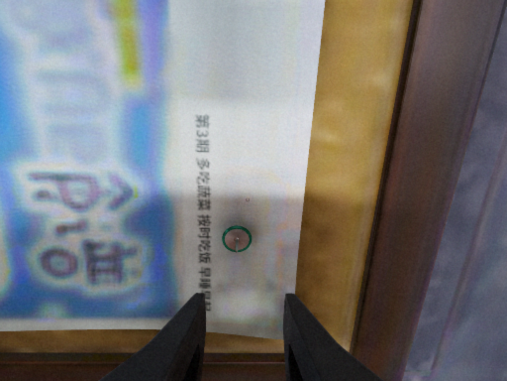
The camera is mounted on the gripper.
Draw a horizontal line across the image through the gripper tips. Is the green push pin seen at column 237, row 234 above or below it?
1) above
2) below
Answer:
1
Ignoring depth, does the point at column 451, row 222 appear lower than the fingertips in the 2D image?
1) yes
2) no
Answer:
2
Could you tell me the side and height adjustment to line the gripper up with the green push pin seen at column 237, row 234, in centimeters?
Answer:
left 0.3 centimeters, up 1.2 centimeters
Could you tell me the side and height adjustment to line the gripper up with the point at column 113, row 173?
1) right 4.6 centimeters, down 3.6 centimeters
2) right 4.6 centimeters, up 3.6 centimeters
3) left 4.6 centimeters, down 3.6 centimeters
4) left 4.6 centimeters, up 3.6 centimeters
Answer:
4
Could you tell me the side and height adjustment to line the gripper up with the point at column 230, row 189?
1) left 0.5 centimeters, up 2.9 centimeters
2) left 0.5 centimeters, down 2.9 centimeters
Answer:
1
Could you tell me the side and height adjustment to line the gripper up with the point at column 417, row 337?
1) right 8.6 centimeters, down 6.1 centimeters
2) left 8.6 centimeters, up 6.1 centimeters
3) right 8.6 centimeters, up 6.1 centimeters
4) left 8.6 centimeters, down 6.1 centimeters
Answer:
1
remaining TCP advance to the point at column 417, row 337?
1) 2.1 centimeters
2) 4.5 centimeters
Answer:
2
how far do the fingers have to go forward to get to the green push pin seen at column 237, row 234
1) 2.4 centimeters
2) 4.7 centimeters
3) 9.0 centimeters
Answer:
1
